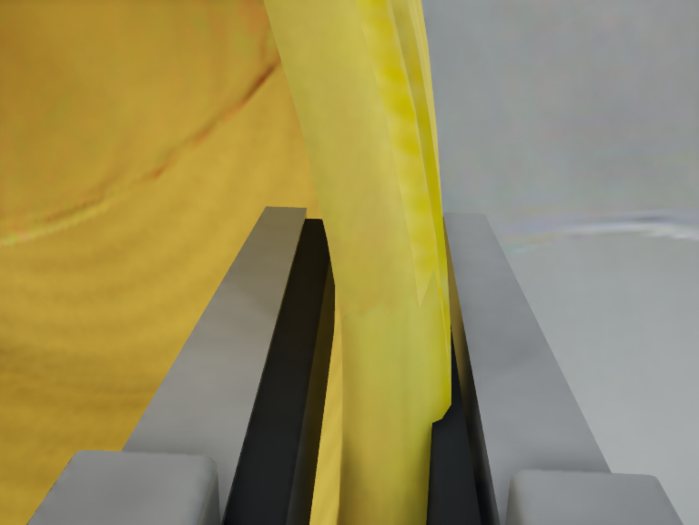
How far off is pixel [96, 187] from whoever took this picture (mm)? The camera sees pixel [96, 187] at a depth of 171 mm.
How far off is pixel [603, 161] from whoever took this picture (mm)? The camera sees pixel [603, 161] at a depth of 188 mm.
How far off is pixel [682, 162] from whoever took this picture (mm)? The camera sees pixel [682, 162] at a depth of 183 mm.
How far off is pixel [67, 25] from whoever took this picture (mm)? The camera sees pixel [67, 25] at a depth of 159 mm.
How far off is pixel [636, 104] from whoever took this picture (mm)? The camera sees pixel [636, 104] at a depth of 181 mm.
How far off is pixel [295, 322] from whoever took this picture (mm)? The camera sees pixel [295, 322] at a depth of 60 mm.
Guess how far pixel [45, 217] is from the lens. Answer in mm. The distance between the lens and pixel [45, 217] is 178 mm.
